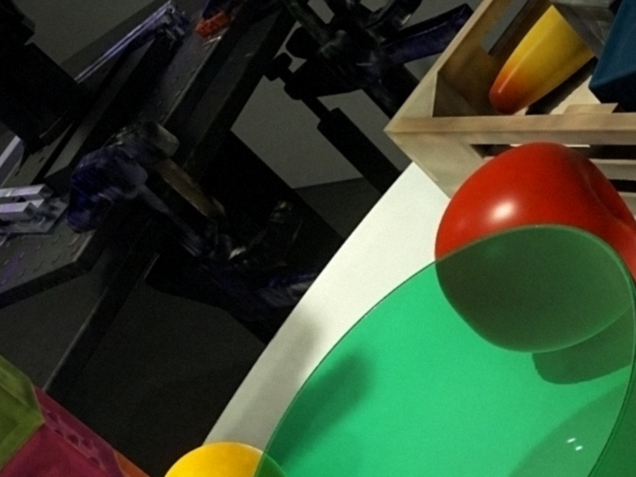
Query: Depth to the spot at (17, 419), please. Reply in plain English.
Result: The depth is 53.7 cm.
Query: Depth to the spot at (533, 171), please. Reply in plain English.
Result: The depth is 46.1 cm.
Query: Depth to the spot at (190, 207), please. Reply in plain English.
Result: The depth is 96.7 cm.
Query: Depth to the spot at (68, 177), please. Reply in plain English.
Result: The depth is 93.4 cm.
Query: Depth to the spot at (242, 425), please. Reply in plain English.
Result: The depth is 65.3 cm.
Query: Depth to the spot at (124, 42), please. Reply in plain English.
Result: The depth is 104.0 cm.
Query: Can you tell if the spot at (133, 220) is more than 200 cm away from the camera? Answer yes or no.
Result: No
